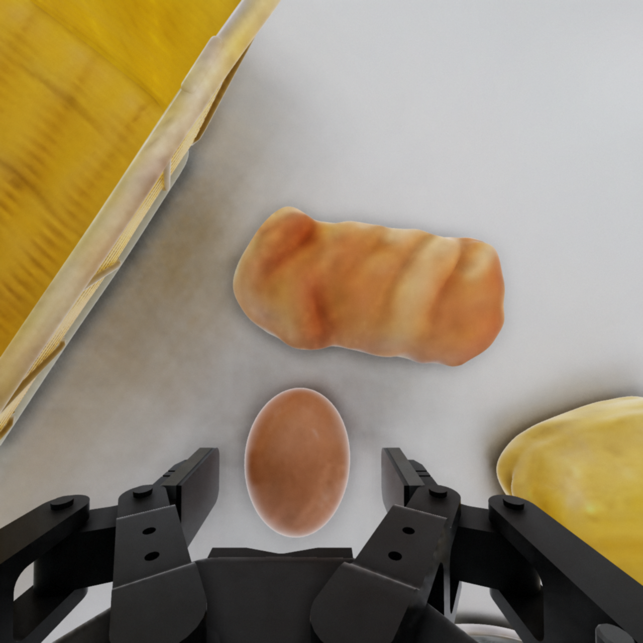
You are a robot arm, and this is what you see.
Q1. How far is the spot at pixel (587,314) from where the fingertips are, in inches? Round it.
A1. The gap is 6 in.

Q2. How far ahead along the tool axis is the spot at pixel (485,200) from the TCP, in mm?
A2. Something like 27 mm.

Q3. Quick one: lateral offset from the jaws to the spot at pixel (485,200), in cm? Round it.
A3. It comes to 9 cm right.

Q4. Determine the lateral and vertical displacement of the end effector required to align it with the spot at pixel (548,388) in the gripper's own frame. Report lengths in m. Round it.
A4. It's 0.12 m right and 0.03 m up in the gripper's frame.

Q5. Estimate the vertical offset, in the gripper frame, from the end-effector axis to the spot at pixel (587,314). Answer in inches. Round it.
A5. For the arm to point straight at the spot at pixel (587,314), its up/down shift in the gripper frame is 3 in up.

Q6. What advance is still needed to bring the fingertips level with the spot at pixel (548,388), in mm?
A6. About 27 mm along the axis.

